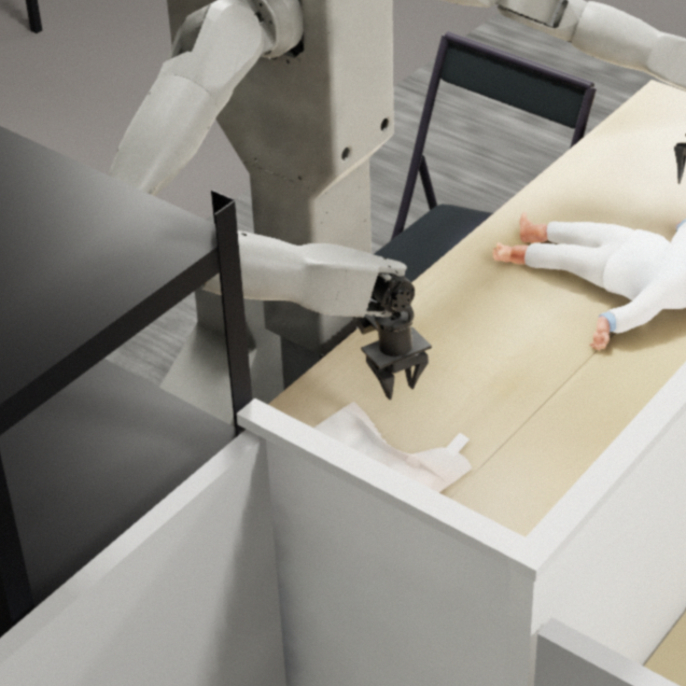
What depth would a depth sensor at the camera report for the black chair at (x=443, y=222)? 3.90 metres
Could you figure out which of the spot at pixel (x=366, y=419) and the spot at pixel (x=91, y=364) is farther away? the spot at pixel (x=366, y=419)
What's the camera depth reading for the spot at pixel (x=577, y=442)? 2.87 metres
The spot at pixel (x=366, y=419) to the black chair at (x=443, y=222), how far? 1.09 metres
